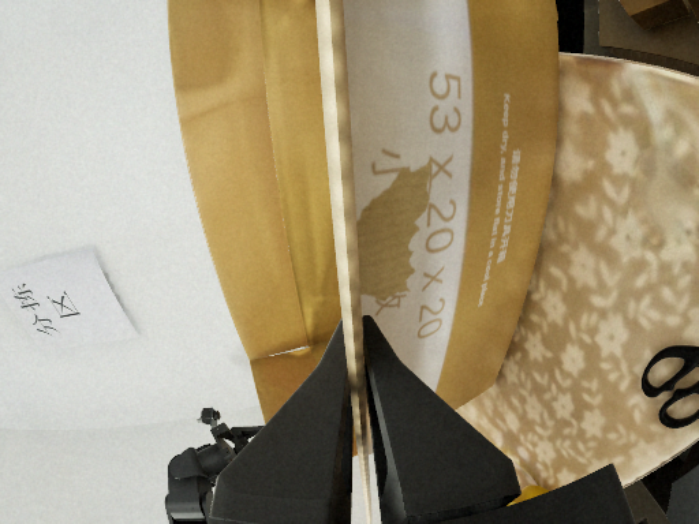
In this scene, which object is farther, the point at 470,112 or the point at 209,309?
the point at 209,309

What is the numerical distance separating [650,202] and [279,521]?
259mm

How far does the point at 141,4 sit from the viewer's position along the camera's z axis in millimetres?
209

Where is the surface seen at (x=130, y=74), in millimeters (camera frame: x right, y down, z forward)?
(-276, -236, 257)

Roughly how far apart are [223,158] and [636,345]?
1.401 ft

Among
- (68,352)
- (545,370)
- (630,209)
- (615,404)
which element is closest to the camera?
(630,209)

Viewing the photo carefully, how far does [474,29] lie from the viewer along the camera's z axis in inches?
5.08

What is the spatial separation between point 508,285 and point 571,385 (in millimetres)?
133

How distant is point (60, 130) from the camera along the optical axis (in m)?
0.247

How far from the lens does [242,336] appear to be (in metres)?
0.397

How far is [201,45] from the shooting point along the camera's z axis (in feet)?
0.724

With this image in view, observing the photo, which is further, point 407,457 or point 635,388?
point 635,388

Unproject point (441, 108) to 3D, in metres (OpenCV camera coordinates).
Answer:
(0.050, -0.084, 0.145)

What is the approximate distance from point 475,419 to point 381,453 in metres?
0.452

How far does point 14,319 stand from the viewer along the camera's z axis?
0.332m

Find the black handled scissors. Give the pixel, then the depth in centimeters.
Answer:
[646,389], 14.0 centimeters

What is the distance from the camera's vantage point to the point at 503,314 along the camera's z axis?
275mm

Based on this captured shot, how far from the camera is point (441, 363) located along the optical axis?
0.260m
